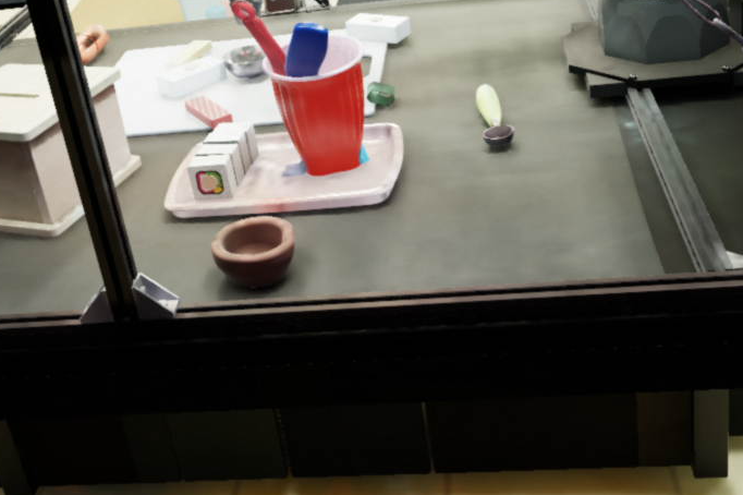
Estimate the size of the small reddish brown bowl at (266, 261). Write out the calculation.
Physical size ≈ 6.7 cm
Edges: (211, 252), (293, 252)
Apparent size = 293 − 211 = 82 px
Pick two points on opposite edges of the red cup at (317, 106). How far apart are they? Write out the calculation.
Physical size ≈ 7.9 cm
Edges: (280, 113), (363, 98)
Apparent size = √((363 − 280)² + (113 − 98)²) = 84 px
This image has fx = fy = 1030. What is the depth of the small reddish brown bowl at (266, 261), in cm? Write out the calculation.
Depth = focal length × physical size ÷ apparent size = 1030 × 6.7 ÷ 82 = 84.2 cm
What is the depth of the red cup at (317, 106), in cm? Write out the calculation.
Depth = focal length × physical size ÷ apparent size = 1030 × 7.9 ÷ 84 = 96.9 cm
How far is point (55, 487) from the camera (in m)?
1.752
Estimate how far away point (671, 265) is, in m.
0.776
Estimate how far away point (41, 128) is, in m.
0.928
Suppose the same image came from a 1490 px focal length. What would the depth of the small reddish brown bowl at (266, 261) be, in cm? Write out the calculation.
Depth = focal length × physical size ÷ apparent size = 1490 × 6.7 ÷ 82 = 121.7 cm
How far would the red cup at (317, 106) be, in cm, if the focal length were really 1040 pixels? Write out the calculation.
Depth = focal length × physical size ÷ apparent size = 1040 × 7.9 ÷ 84 = 97.8 cm
